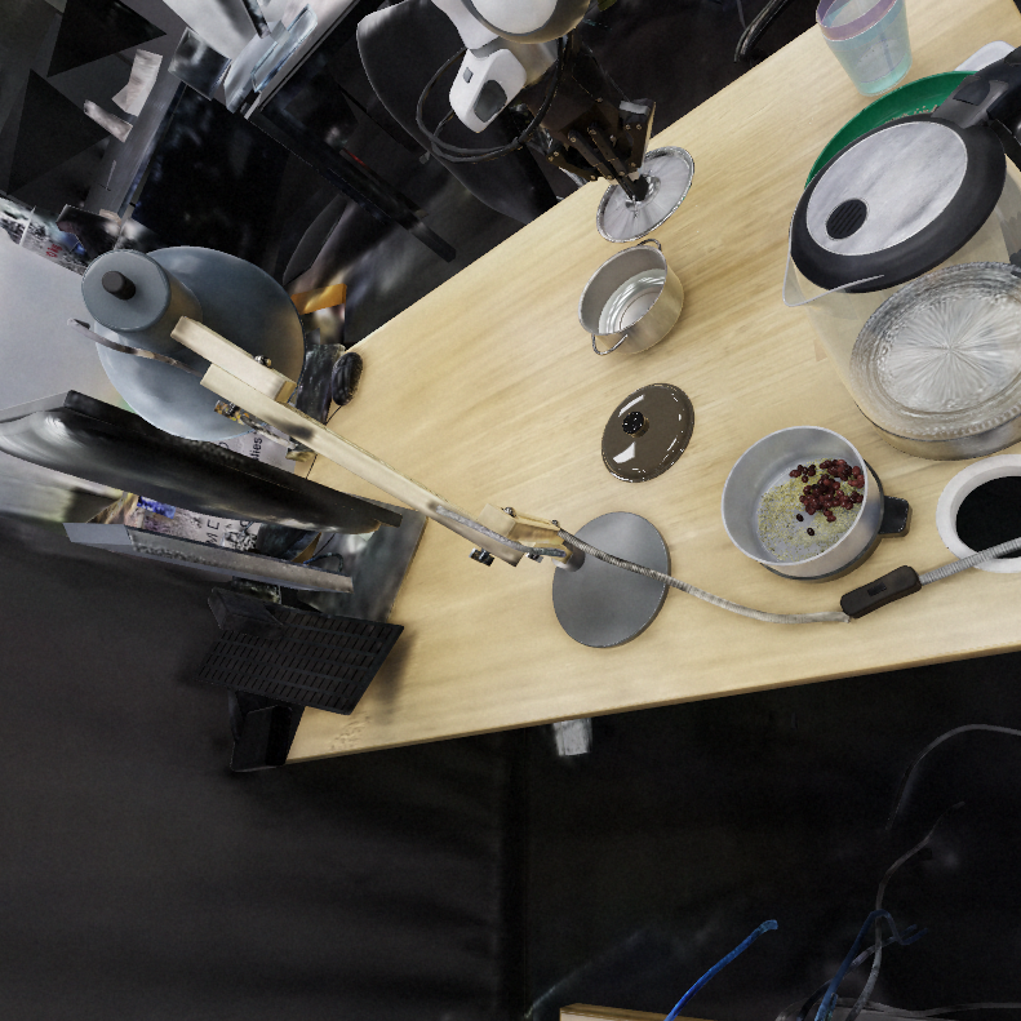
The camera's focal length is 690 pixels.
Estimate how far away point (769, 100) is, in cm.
82.5
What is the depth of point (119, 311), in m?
0.429
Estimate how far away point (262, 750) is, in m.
0.996
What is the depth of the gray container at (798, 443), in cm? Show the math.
True size ≈ 13.6 cm
Edges: (748, 447), (861, 565)
Apparent size = sqrt((861 - 748)^2 + (565 - 447)^2) = 163 px
Distance = focal length * true size / apparent size = 690 * 13.6 / 163 = 57.6 cm
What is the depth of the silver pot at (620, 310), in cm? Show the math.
True size ≈ 12.1 cm
Edges: (582, 325), (677, 278)
Apparent size = sqrt((677 - 582)^2 + (325 - 278)^2) = 106 px
Distance = focal length * true size / apparent size = 690 * 12.1 / 106 = 78.8 cm
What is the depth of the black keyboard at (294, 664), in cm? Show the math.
True size ≈ 13.1 cm
Edges: (286, 702), (307, 610)
Apparent size = sqrt((307 - 286)^2 + (702 - 610)^2) = 94 px
Distance = focal length * true size / apparent size = 690 * 13.1 / 94 = 96.2 cm
